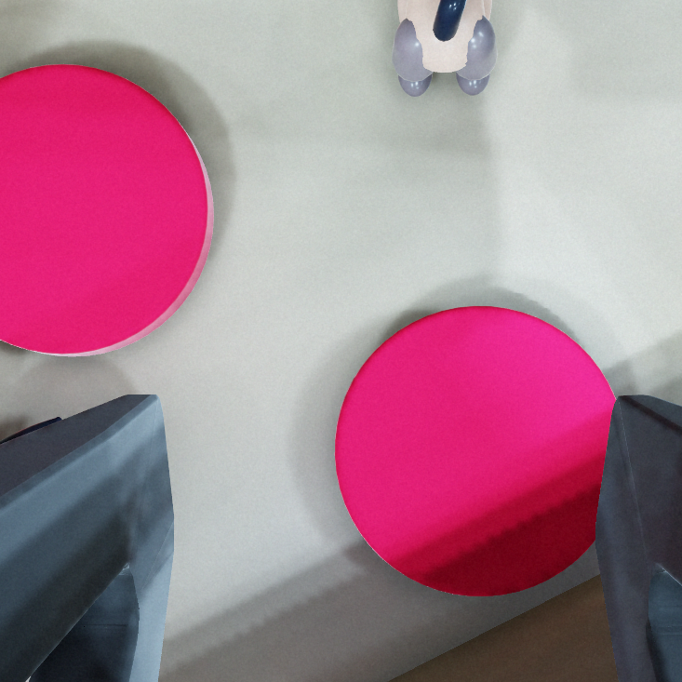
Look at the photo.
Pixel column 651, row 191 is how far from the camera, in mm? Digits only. 167
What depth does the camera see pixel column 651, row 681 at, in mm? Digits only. 68
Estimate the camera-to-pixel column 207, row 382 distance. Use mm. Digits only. 166
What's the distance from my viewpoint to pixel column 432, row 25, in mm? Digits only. 150
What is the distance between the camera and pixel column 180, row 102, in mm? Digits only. 169
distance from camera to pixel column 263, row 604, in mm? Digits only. 163
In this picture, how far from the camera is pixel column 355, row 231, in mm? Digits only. 167
